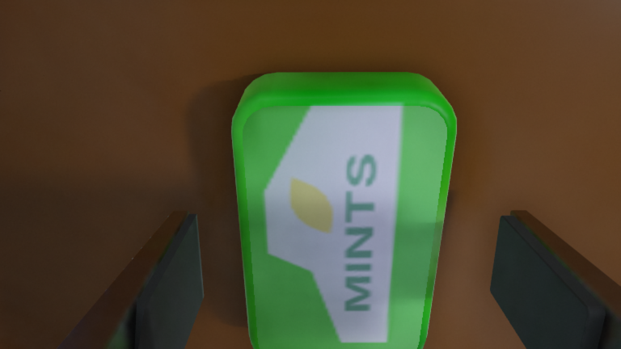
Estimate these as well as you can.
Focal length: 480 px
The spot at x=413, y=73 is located 5 centimetres from the end effector's fingertips.
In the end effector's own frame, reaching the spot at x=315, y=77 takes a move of 1 centimetre left, 5 centimetres up and 1 centimetre forward.
